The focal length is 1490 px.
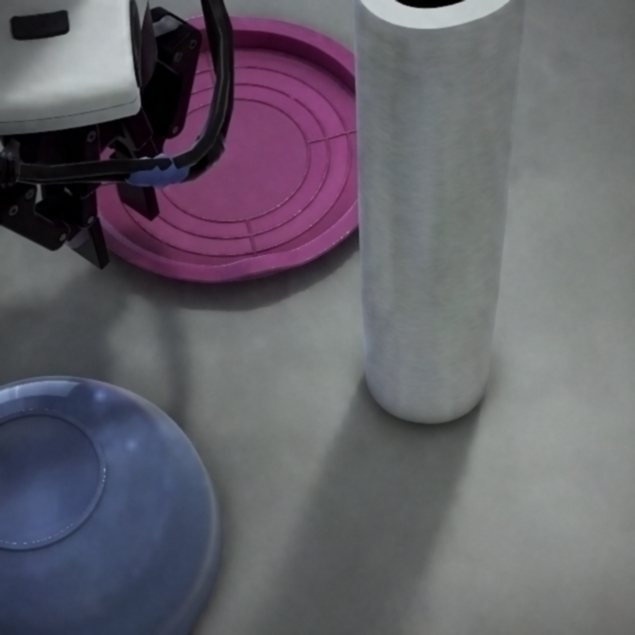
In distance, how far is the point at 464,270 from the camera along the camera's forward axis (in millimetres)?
608

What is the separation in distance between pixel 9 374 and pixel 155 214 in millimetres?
109

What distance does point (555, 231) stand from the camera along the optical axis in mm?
773

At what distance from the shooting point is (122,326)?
0.758 metres

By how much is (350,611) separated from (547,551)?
3.71 inches

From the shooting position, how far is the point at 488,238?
599 mm

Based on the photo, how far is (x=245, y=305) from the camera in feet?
2.496

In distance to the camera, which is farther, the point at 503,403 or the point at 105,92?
the point at 503,403

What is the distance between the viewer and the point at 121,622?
63.0cm

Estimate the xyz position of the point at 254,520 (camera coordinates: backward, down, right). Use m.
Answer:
(-0.698, 0.095, -0.030)

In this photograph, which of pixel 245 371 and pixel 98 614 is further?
pixel 245 371

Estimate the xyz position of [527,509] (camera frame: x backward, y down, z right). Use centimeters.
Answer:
(-69.3, 8.9, 9.8)

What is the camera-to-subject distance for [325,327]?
0.751 m

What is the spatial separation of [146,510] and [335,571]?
0.332 ft

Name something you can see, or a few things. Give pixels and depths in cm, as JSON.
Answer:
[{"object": "white paper roll", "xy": [421, 172], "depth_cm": 54.8}]

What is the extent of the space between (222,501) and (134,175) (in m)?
0.193

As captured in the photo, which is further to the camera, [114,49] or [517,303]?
[517,303]

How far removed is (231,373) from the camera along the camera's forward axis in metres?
0.740
